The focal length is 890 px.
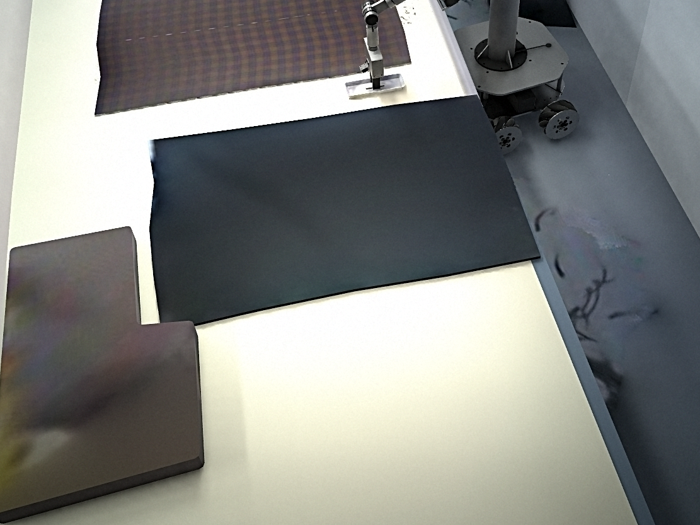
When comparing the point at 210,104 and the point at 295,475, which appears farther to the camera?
the point at 210,104

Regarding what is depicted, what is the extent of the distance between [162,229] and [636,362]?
1.894 m

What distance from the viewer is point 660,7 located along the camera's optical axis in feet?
12.600

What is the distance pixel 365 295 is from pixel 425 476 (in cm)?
63.7

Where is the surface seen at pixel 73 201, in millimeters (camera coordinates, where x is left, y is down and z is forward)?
(975, -213, 3168)

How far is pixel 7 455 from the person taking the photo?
8.173 feet

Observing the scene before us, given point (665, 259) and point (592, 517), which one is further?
point (665, 259)

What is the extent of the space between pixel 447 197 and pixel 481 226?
17.1 centimetres

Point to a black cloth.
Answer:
(447, 188)

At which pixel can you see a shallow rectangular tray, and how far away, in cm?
[395,81], 345.6 cm

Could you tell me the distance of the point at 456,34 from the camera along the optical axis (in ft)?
14.240

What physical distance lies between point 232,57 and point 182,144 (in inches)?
20.43

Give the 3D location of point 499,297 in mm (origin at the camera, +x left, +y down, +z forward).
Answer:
(-470, 109, 2795)

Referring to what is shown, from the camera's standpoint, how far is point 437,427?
99.60 inches

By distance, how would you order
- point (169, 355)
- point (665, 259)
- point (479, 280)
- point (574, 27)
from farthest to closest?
point (574, 27) → point (665, 259) → point (479, 280) → point (169, 355)

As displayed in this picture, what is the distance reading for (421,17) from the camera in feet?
12.146

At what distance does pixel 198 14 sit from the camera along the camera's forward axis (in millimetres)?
3798

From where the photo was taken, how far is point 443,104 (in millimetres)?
3342

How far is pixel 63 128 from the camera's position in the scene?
3.412 m
